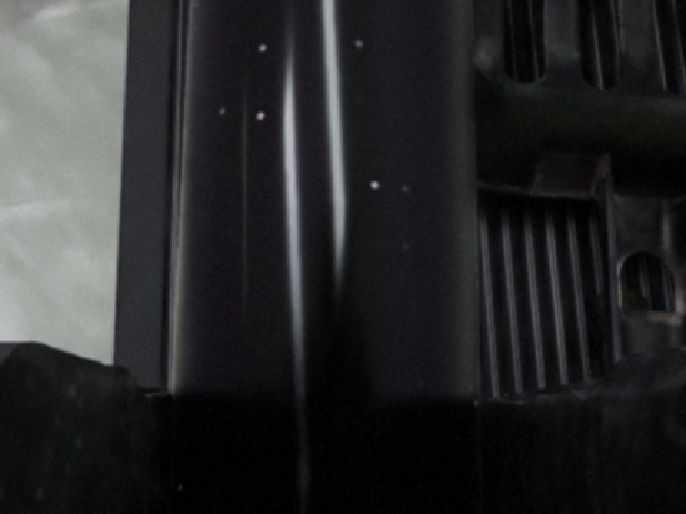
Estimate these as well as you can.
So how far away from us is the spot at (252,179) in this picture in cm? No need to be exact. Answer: 10
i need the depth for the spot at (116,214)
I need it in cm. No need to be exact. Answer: 28
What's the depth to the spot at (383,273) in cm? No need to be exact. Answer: 10
